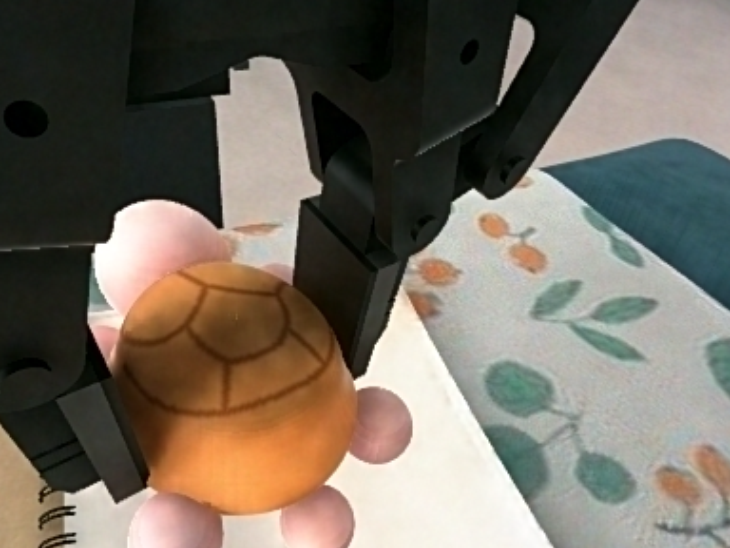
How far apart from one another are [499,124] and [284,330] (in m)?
0.048

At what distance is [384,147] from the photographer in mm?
64

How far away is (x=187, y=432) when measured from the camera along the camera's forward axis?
0.073 m

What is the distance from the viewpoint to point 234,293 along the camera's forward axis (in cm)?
8.6

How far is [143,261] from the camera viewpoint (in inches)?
3.84

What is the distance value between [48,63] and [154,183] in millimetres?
387

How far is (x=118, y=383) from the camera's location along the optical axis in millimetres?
79

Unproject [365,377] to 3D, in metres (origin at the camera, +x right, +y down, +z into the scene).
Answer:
(-0.001, 0.044, 0.195)

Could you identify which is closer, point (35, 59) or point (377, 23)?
point (35, 59)

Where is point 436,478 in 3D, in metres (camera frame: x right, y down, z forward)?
(0.024, 0.074, 0.169)

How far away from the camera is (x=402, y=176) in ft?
0.220

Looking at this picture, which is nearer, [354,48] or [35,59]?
[35,59]

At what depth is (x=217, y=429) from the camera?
0.073 meters

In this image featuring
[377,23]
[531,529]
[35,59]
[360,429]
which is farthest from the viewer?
[531,529]

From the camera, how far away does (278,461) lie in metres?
0.077

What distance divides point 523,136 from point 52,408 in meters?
0.079

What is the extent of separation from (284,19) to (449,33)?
16 millimetres
